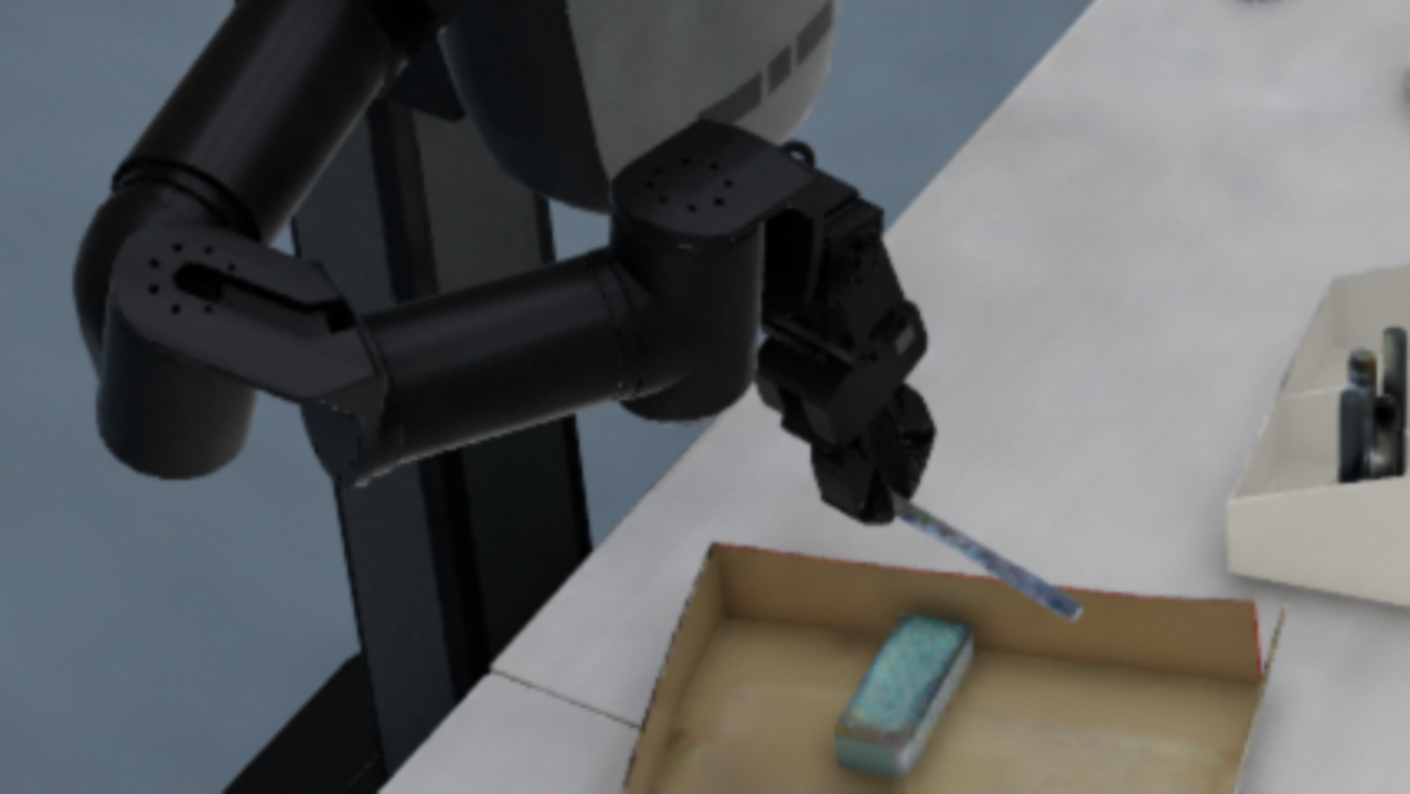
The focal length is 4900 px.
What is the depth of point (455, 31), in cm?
271.2
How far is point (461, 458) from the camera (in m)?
3.090
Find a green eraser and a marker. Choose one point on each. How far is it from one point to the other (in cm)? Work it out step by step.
Green eraser: pixel (892, 683), depth ~ 283.8 cm
Marker: pixel (1027, 587), depth ~ 267.0 cm
Offset across the image ~ 10.4 cm
Depth offset = 283.8 - 267.0 = 16.8 cm
Straight-line distance = sqrt(offset across the image**2 + depth offset**2) = sqrt(10.4**2 + 16.8**2) = 19.8 cm
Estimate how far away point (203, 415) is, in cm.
233.7
